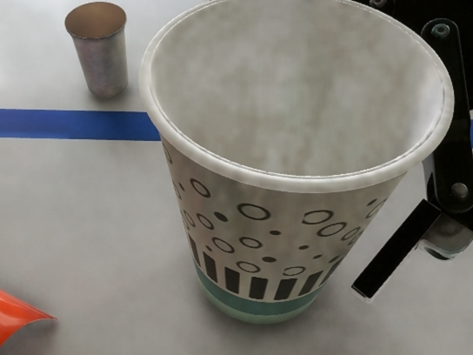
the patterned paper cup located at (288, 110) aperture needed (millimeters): 81
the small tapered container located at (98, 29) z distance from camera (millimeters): 259
